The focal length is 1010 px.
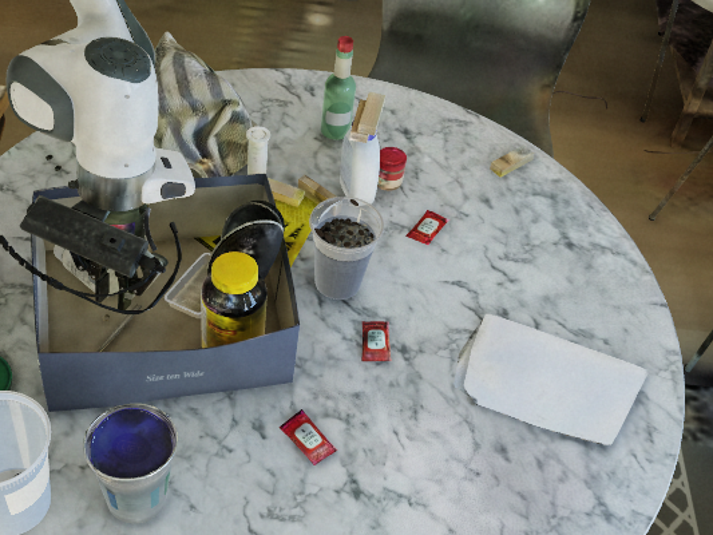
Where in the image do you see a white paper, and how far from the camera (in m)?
(521,364), 1.341 m

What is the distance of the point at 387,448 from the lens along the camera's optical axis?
4.078 ft

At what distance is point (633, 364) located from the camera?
53.67 inches

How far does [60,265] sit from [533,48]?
122.6 centimetres

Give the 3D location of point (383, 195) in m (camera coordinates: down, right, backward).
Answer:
(-0.109, 0.041, -1.541)

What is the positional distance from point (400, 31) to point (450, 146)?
2.251ft

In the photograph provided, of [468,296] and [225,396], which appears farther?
[468,296]

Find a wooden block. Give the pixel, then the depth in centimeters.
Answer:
[500, 163], 159.5 centimeters

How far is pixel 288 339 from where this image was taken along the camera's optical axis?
1.218m

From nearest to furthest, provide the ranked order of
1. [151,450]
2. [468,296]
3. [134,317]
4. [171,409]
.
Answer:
[151,450]
[171,409]
[134,317]
[468,296]

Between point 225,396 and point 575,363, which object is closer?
point 225,396

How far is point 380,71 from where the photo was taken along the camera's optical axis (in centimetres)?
224.1

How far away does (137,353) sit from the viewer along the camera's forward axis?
115.8cm

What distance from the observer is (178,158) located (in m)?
1.195

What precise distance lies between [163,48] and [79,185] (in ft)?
1.608

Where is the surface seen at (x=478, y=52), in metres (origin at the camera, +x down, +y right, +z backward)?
(-0.472, 0.267, -2.230)

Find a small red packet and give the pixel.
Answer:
(372, 343)

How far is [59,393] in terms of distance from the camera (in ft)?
3.942

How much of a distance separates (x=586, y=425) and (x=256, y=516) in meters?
0.434

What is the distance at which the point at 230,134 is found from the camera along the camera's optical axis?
1.504m
